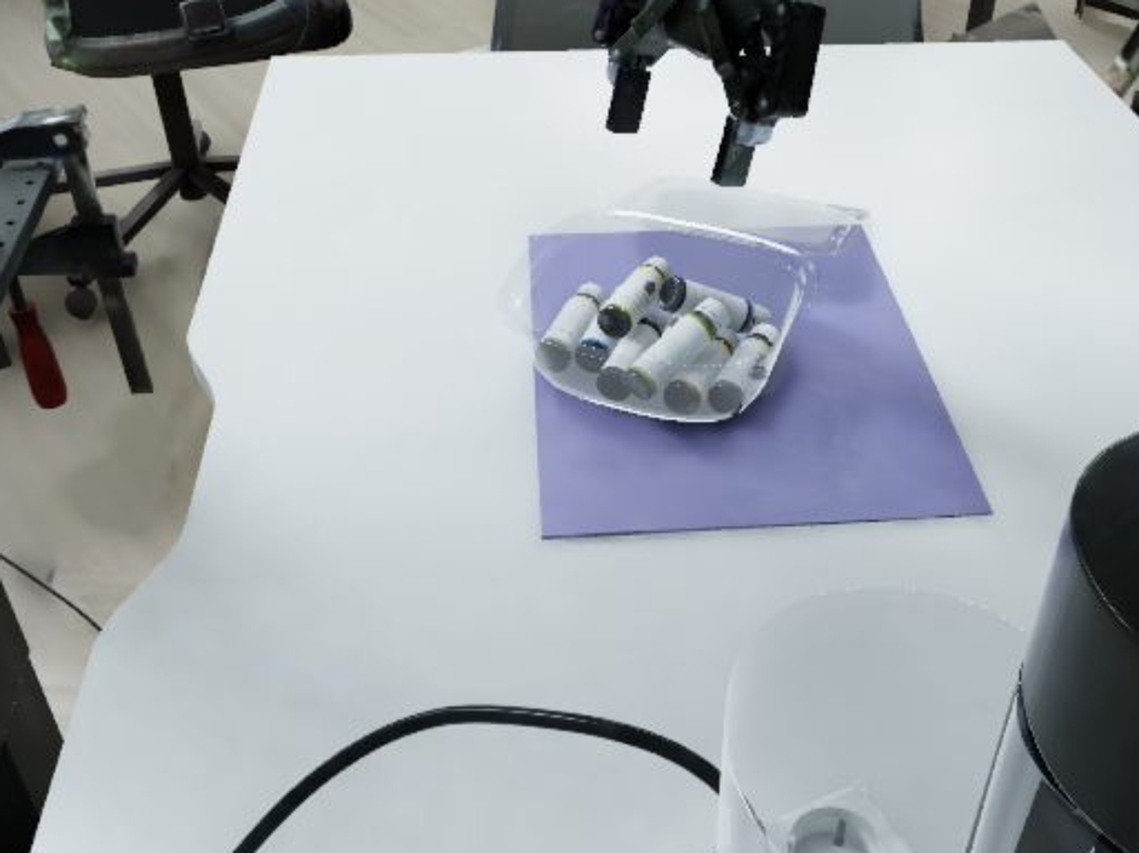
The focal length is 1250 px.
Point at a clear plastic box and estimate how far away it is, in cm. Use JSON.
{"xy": [676, 212], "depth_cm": 91.9}
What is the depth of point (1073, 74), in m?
1.24
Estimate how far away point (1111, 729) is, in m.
0.28
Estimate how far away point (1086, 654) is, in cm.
28.0
